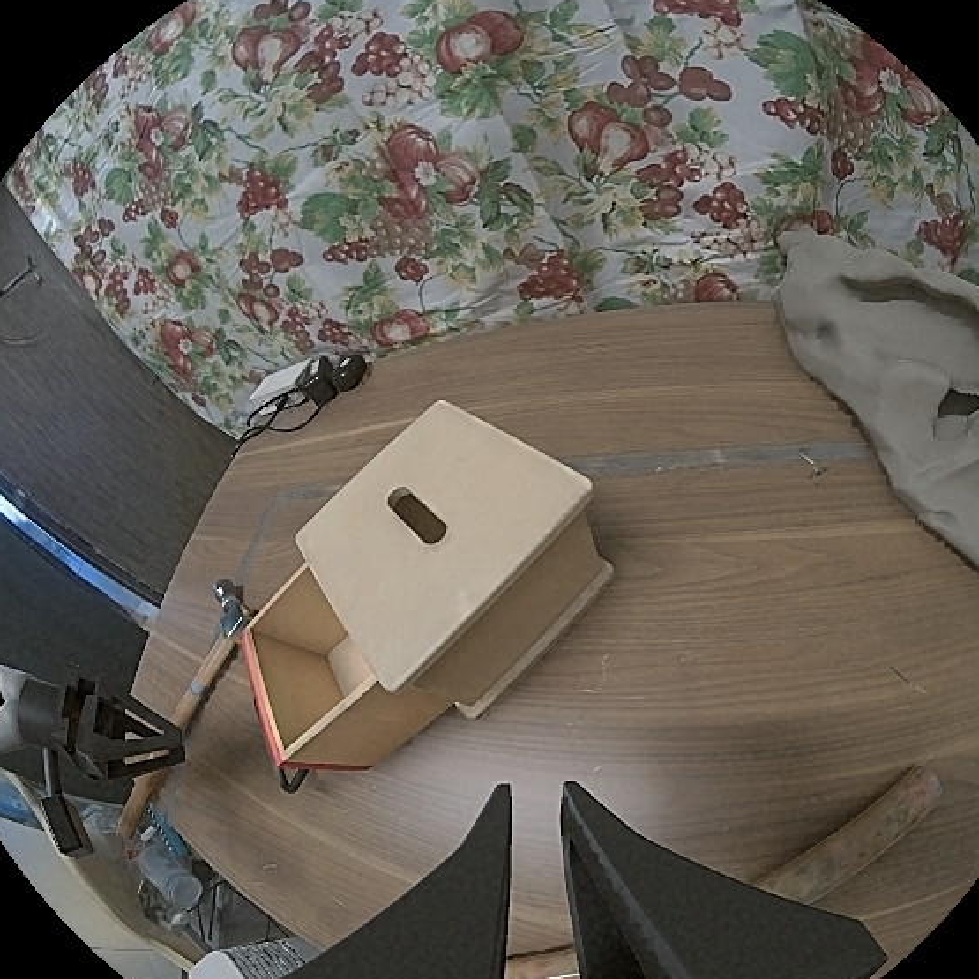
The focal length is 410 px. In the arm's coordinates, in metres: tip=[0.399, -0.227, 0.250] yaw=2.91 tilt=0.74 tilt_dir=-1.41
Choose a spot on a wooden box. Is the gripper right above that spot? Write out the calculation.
Wooden box: pixel (480, 533)
Spot straight below the gripper: (607, 775)
Error right in the image ≈ -0.043 m
Error up in the image ≈ 0.125 m
Image right, in the arm's axes = (cos(yaw), sin(yaw)) = (cos(2.91), sin(2.91)) = (-0.973, 0.230)
Image up, in the arm's axes = (-sin(yaw), cos(yaw)) = (-0.230, -0.973)
Move = error right * image right + error up * image up = -0.043 * (-0.973, 0.230) + 0.125 * (-0.230, -0.973) = (0.013, -0.132) m
New position = tip + move = (0.399, -0.227) + (0.013, -0.132) = (0.412, -0.359) m
Distance to move = sqrt(0.013^2 + (-0.132)^2) = 0.133 m
Lined up (within 0.02 m)? 0.133 >= 0.02, so no
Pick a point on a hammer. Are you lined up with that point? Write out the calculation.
Hammer: pixel (235, 616)
Spot straight below the gripper: (607, 775)
Error right in the image ≈ -0.367 m
Error up in the image ≈ 0.132 m
Image right, in the arm's axes = (cos(yaw), sin(yaw)) = (cos(2.91), sin(2.91)) = (-0.973, 0.230)
Image up, in the arm's axes = (-sin(yaw), cos(yaw)) = (-0.230, -0.973)
Move = error right * image right + error up * image up = -0.367 * (-0.973, 0.230) + 0.132 * (-0.230, -0.973) = (0.327, -0.213) m
New position = tip + move = (0.399, -0.227) + (0.327, -0.213) = (0.726, -0.440) m
Distance to move = sqrt(0.327^2 + (-0.213)^2) = 0.390 m
Lined up (within 0.02 m)? 0.390 >= 0.02, so no
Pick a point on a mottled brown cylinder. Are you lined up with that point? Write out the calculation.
Mottled brown cylinder: pixel (815, 859)
Spot straight below the gripper: (607, 775)
Error right in the image ≈ 0.122 m
Error up in the image ≈ -0.076 m
Image right, in the arm's axes = (cos(yaw), sin(yaw)) = (cos(2.91), sin(2.91)) = (-0.973, 0.230)
Image up, in the arm's axes = (-sin(yaw), cos(yaw)) = (-0.230, -0.973)
Move = error right * image right + error up * image up = 0.122 * (-0.973, 0.230) + (-0.076) * (-0.230, -0.973) = (-0.101, 0.102) m
New position = tip + move = (0.399, -0.227) + (-0.101, 0.102) = (0.298, -0.125) m
Distance to move = sqrt((-0.101)^2 + 0.102^2) = 0.144 m
Lined up (within 0.02 m)? 0.144 >= 0.02, so no
